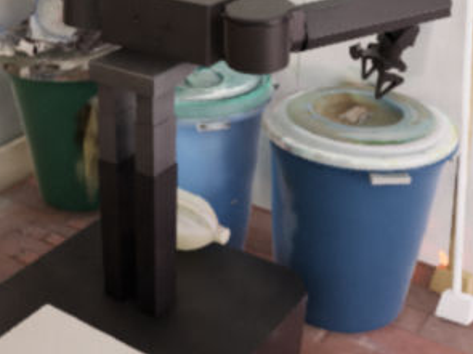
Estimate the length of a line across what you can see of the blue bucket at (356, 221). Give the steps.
True size ≈ 38.0 cm
Opposite edges: (272, 235), (424, 237)
Size in pixels = √((424 − 272)² + (237 − 235)²) = 152 px
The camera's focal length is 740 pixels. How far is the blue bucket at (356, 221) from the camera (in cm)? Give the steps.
Distance = focal length × true size ÷ size in pixels = 740 × 38.0 ÷ 152 = 185.0 cm
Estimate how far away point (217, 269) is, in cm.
179.3
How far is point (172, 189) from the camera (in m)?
1.528
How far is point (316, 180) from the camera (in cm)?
173.5
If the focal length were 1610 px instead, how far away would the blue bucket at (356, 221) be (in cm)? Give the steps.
Distance = focal length × true size ÷ size in pixels = 1610 × 38.0 ÷ 152 = 402.5 cm
